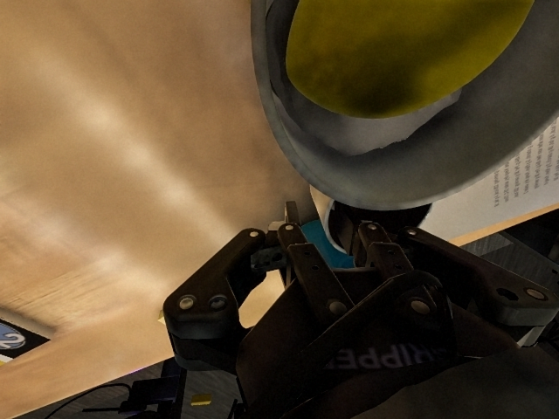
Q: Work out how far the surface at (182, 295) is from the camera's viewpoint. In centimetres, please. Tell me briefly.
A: The camera is separated from the surface at (182, 295) by 7.8cm.
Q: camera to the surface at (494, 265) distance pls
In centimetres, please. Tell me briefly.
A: In camera coordinates, the surface at (494, 265) has a depth of 9.4cm.
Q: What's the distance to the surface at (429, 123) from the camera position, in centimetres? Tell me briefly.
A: The estimated depth of the surface at (429, 123) from the camera is 9.8cm.
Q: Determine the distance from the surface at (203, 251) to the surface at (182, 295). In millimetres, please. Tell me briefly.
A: The distance separating the surface at (203, 251) and the surface at (182, 295) is roughly 154mm.
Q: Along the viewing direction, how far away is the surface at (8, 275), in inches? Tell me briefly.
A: From where the picture was taken, the surface at (8, 275) is about 8.0in away.
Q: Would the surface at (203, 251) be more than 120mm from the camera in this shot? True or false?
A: True.
